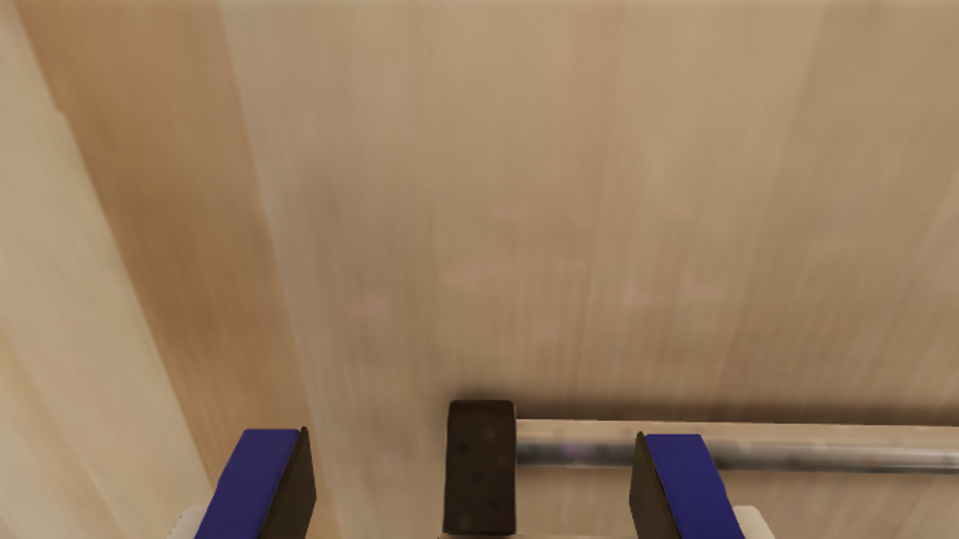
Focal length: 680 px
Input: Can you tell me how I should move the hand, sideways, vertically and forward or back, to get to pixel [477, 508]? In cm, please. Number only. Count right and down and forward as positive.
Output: +0.1, +2.2, +1.2
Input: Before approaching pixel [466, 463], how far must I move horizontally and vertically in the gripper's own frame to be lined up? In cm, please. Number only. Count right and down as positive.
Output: -0.2, +1.6
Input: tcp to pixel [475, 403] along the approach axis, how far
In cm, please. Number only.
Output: 3.4
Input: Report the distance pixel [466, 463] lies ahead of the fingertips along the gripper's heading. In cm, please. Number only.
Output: 1.9
